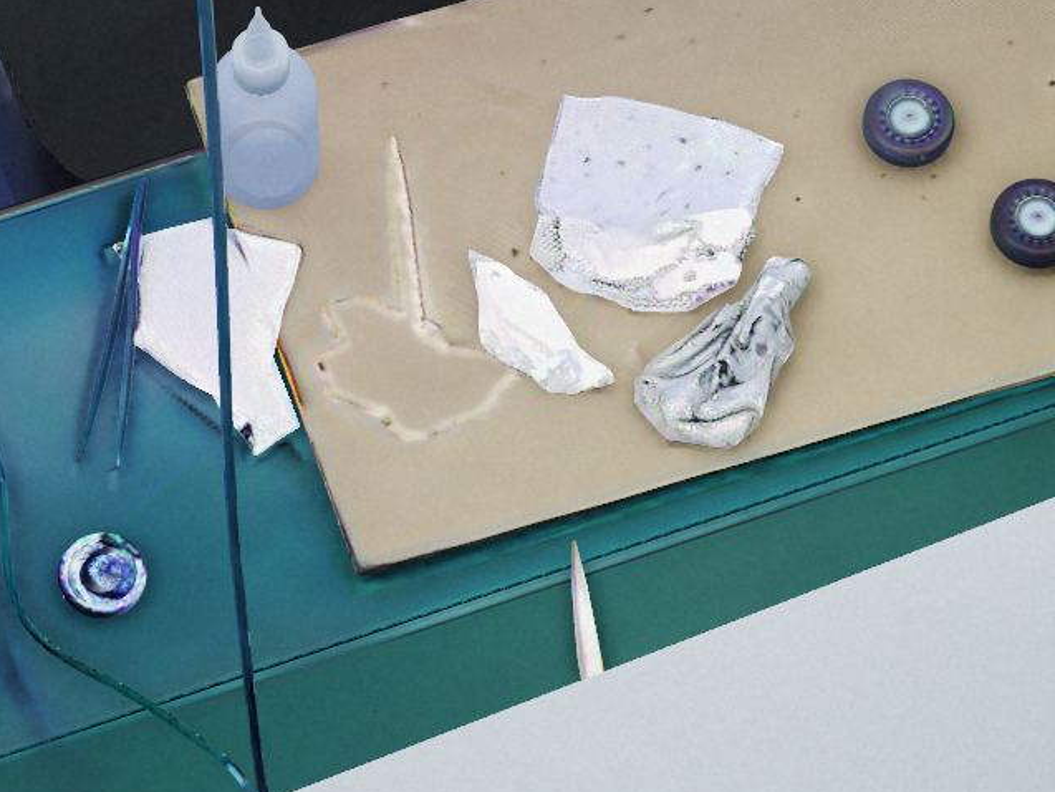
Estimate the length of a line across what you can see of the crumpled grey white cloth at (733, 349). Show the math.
Actual size ≈ 4.6 cm
Endpoints: (706, 318), (769, 391)
Size in pixels = √((769 − 706)² + (391 − 318)²) = 96 px
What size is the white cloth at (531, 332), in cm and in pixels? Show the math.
Actual size ≈ 7.4 cm
Endpoints: (478, 298), (611, 384)
Size in pixels = √((611 − 478)² + (384 − 298)²) = 158 px
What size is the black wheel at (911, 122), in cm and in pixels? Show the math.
Actual size ≈ 4.4 cm
Endpoints: (861, 122), (955, 122)
Size in pixels = 955 − 861 = 94 px
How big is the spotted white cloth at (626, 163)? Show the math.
Actual size ≈ 10.4 cm
Endpoints: (548, 152), (766, 183)
Size in pixels = √((766 − 548)² + (183 − 152)²) = 220 px
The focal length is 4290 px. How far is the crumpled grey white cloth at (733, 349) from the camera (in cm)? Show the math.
Depth = focal length × actual size ÷ size in pixels = 4290 × 4.6 ÷ 96 = 205.6 cm
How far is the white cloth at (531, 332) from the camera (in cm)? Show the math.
Depth = focal length × actual size ÷ size in pixels = 4290 × 7.4 ÷ 158 = 200.9 cm
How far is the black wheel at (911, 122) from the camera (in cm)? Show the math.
Depth = focal length × actual size ÷ size in pixels = 4290 × 4.4 ÷ 94 = 200.8 cm
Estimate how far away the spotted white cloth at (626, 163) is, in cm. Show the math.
Depth = focal length × actual size ÷ size in pixels = 4290 × 10.4 ÷ 220 = 202.8 cm
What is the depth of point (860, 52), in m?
2.05
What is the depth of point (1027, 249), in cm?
199.1
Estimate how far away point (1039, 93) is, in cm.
204.0
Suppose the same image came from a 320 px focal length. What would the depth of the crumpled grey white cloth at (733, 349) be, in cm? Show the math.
Depth = focal length × actual size ÷ size in pixels = 320 × 4.6 ÷ 96 = 15.3 cm
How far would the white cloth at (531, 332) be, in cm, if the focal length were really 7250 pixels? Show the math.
Depth = focal length × actual size ÷ size in pixels = 7250 × 7.4 ÷ 158 = 339.6 cm
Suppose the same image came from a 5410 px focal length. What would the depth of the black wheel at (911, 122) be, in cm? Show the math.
Depth = focal length × actual size ÷ size in pixels = 5410 × 4.4 ÷ 94 = 253.2 cm
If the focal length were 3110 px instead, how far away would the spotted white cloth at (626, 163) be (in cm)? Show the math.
Depth = focal length × actual size ÷ size in pixels = 3110 × 10.4 ÷ 220 = 147.0 cm
